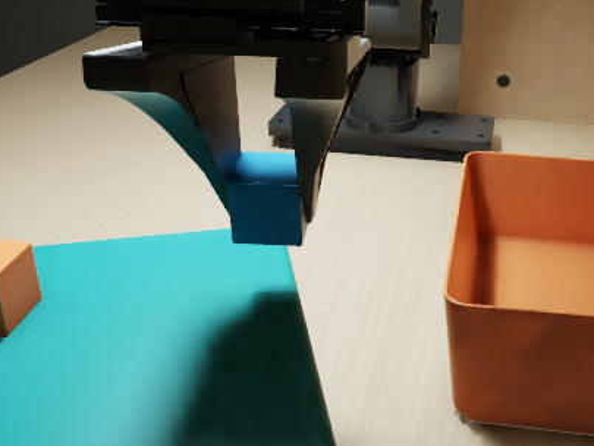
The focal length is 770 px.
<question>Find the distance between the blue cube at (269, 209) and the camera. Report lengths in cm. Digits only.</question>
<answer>31.8</answer>
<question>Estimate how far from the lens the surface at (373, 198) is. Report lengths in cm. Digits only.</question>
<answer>59.8</answer>
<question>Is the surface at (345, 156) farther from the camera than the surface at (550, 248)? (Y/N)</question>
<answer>Y.</answer>
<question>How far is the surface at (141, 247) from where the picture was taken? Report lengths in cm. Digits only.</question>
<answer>39.9</answer>
